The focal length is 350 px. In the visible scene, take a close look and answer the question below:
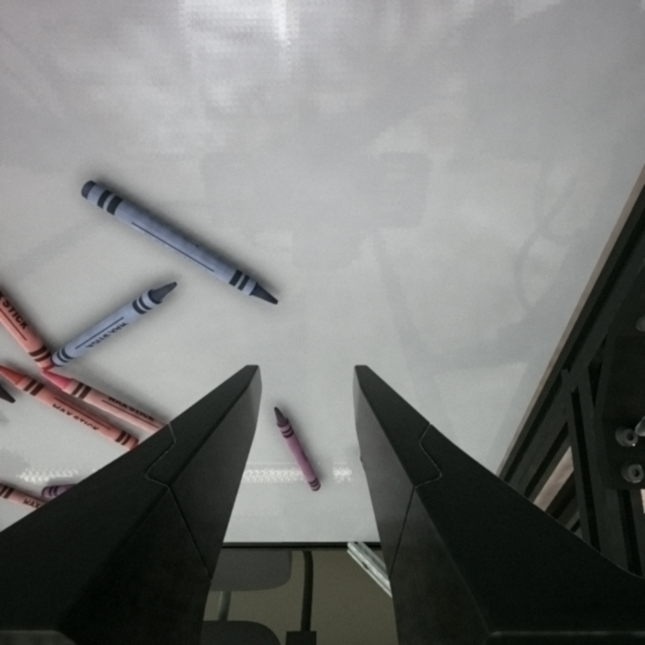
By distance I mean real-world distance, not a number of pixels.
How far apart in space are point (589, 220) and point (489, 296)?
52mm

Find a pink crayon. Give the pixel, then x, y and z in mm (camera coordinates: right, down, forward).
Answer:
(88, 390), at (-137, 40, 202)

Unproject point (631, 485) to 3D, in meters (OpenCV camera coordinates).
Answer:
(0.145, 0.077, 0.162)

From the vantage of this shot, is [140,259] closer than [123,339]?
Yes

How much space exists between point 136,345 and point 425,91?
0.611ft

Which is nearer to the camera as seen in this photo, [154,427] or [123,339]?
[123,339]

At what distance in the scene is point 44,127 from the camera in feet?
0.439

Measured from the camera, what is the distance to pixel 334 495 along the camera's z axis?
0.285m

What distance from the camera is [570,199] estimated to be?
150 mm

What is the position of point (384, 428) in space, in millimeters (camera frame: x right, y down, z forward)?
(13, 22, 71)

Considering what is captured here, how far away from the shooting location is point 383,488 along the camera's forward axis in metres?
0.074

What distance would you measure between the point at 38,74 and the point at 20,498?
306 millimetres

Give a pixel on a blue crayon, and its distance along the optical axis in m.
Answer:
(147, 302), 0.169 m

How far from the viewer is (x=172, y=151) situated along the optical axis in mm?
139

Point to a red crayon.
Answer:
[65, 403]

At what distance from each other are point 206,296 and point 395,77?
0.125 m

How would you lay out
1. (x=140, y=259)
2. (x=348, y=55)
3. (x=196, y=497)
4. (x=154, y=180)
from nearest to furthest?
(x=196, y=497) < (x=348, y=55) < (x=154, y=180) < (x=140, y=259)

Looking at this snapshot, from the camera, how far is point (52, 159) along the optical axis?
140 millimetres

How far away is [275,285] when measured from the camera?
0.568 feet

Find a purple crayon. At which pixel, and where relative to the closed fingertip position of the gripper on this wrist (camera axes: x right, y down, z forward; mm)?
(302, 459), offset (-9, 81, 135)

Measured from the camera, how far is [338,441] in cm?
24.4
